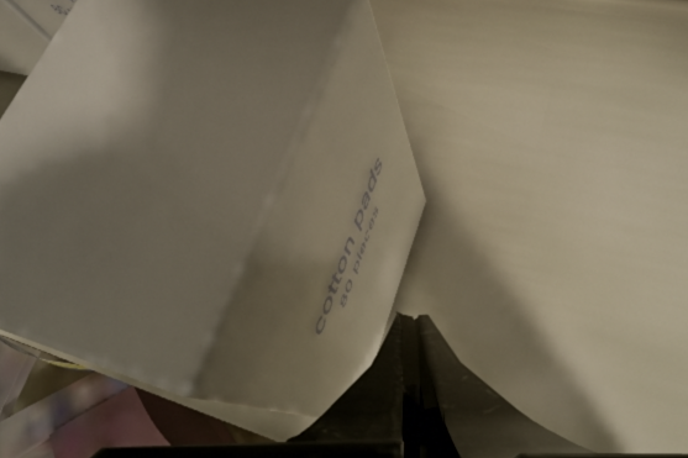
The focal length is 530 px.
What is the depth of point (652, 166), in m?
0.263
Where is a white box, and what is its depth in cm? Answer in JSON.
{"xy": [272, 264], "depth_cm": 13.2}
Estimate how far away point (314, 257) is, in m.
0.155
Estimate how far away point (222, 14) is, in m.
0.150
